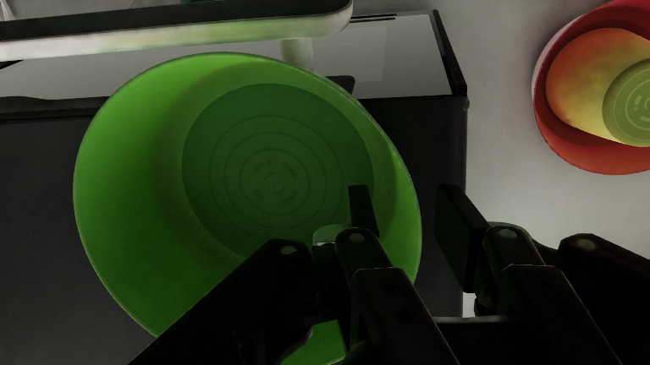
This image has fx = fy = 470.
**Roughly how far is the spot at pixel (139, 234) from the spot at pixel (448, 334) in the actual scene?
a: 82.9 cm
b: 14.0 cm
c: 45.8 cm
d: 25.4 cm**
b

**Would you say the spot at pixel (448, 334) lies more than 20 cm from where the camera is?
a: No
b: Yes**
a

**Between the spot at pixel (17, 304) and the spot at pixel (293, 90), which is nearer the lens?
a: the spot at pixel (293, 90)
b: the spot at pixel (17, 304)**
a

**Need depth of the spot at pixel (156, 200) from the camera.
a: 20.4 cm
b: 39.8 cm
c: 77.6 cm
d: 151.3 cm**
a

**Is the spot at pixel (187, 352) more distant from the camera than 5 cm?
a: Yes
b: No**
a

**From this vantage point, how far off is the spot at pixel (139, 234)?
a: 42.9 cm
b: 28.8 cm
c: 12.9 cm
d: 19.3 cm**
d

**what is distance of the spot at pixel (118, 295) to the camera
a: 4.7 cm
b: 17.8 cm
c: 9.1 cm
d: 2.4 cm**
b

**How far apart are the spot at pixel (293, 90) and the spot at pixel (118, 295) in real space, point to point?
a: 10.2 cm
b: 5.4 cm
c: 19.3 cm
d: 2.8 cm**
a

